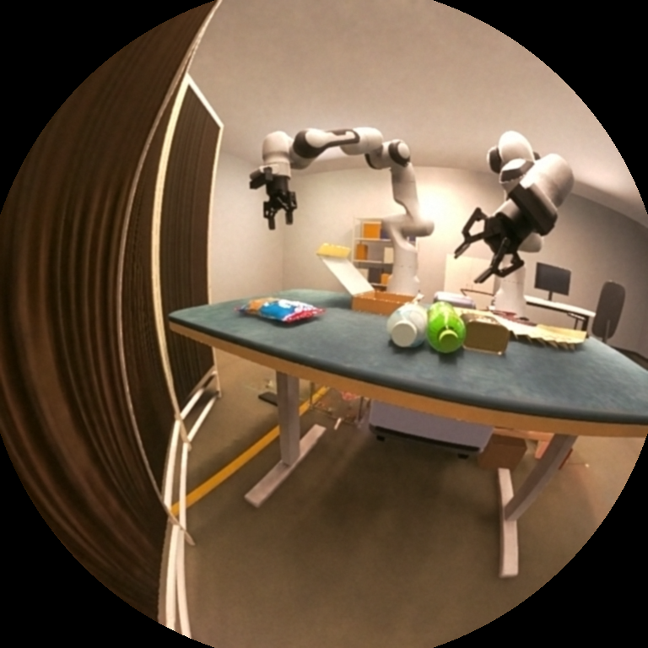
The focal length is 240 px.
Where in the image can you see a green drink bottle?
[442,317]

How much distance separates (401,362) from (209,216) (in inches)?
50.08

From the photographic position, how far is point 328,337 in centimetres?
42.0

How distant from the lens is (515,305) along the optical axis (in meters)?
0.727

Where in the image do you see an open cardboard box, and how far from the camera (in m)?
[338, 268], 0.725 m

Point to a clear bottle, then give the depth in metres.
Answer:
(405, 314), 0.366 metres

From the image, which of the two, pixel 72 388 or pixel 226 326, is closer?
pixel 72 388

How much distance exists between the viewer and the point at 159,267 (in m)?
0.719

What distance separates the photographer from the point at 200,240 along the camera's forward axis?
1062 millimetres

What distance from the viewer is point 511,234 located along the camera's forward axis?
30.6 cm

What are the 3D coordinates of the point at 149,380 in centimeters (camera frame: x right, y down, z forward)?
(-53.7, 17.6, 57.3)

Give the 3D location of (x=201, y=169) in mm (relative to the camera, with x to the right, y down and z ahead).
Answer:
(-626, -790, 906)

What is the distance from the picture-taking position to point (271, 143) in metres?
0.575

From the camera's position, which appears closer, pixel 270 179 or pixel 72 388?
pixel 72 388

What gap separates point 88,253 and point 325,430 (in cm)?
121.1

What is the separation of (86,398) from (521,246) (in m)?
1.308

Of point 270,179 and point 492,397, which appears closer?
point 492,397

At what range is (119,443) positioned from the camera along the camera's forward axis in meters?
0.274

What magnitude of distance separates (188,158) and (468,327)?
48.35 inches

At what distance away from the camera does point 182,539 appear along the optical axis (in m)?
0.399
